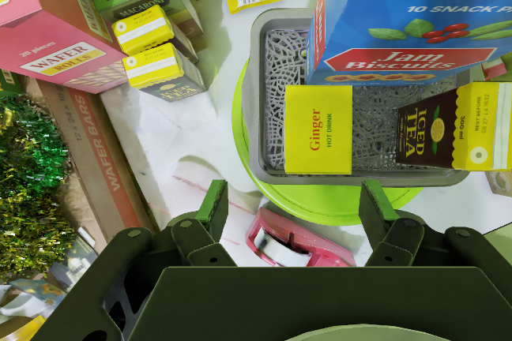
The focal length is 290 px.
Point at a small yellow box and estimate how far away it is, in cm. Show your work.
Pixel: (316, 146)
Endpoints: (318, 85), (318, 174)
Size in the image = 174 - 85 = 89 px
Actual size: about 6.5 cm
Depth = focal length * actual size / size in the image = 290 * 6.5 / 89 = 21.2 cm
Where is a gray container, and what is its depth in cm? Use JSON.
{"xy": [257, 83], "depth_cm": 31.2}
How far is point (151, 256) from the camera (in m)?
0.11
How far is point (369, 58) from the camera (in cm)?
22.1
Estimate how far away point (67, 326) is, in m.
0.08
